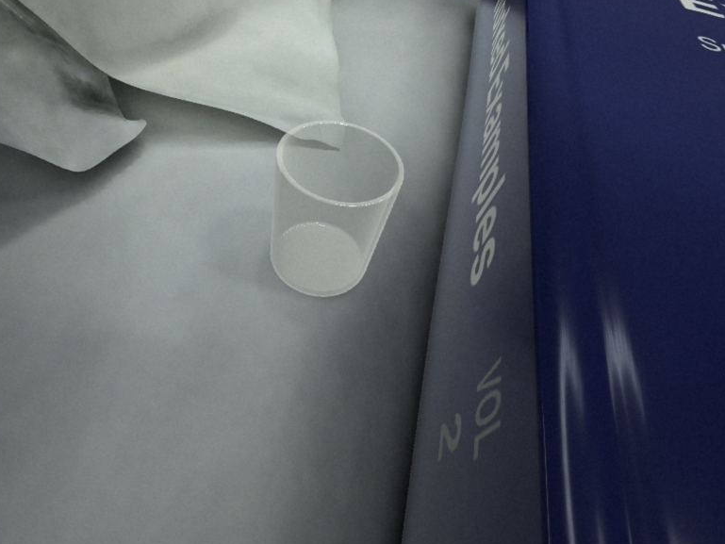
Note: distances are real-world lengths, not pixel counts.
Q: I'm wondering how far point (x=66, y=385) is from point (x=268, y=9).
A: 5.5 inches
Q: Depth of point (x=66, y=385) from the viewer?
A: 2.8 inches
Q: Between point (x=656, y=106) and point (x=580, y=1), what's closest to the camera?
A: point (x=656, y=106)
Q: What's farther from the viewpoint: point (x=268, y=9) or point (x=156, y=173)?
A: point (x=268, y=9)
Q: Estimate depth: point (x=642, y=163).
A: 3.0 inches
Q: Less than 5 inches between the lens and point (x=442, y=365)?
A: yes
